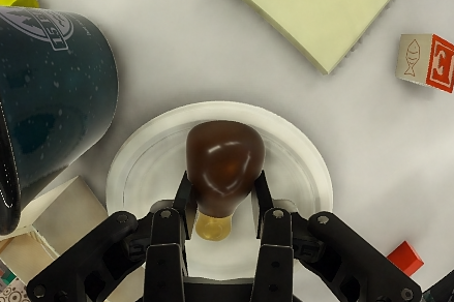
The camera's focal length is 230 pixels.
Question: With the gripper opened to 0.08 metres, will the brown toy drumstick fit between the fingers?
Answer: yes

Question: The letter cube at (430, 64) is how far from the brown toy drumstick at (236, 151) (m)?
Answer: 0.119

